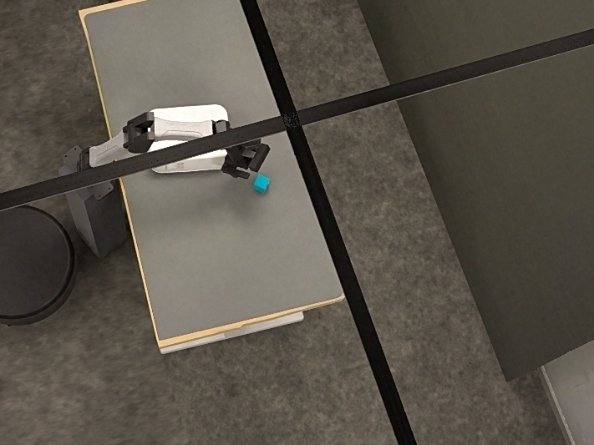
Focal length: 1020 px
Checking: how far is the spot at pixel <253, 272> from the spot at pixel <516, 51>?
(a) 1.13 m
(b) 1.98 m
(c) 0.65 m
(b) 1.98 m
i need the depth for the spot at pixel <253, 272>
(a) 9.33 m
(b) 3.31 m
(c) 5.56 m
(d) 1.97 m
(b) 3.31 m
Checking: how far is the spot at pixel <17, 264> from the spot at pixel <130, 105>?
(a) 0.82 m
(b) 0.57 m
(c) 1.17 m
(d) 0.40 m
(a) 0.82 m
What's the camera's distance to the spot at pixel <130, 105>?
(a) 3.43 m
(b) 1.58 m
(a) 3.43 m
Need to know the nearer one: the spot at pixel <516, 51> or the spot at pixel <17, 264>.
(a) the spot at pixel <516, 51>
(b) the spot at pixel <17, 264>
(a) the spot at pixel <516, 51>
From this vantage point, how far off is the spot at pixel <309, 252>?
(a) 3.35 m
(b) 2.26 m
(a) 3.35 m
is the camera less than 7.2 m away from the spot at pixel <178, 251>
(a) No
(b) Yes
(b) Yes
